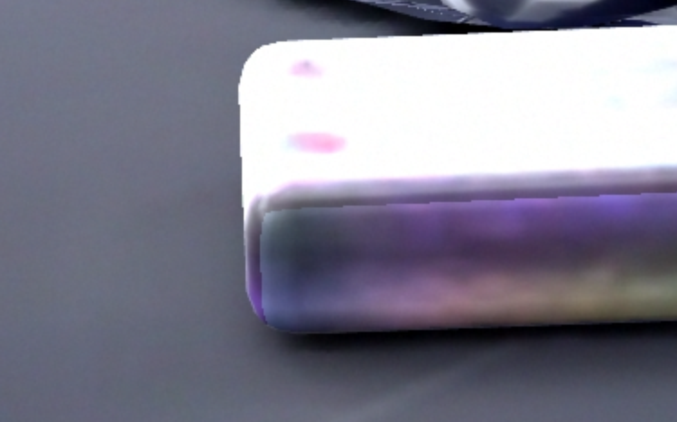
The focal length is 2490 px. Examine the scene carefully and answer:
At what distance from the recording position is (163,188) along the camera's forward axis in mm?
292

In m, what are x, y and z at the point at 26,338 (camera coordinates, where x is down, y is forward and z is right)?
(0.013, 0.254, -0.032)

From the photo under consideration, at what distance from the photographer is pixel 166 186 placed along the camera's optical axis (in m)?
0.29

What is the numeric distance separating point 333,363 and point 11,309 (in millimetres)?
36

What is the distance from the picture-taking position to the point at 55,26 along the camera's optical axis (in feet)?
1.15

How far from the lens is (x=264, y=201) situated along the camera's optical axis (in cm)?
24.6

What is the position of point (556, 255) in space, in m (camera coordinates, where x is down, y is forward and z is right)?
(0.004, 0.246, 0.022)

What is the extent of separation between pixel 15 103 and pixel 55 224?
43 millimetres

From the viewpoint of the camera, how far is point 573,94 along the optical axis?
26.9 centimetres

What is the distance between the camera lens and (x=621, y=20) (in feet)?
1.10

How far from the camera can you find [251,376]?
0.24m

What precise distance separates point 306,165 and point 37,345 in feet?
0.11

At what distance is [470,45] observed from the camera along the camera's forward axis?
11.22 inches

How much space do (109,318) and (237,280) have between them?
1.6 centimetres

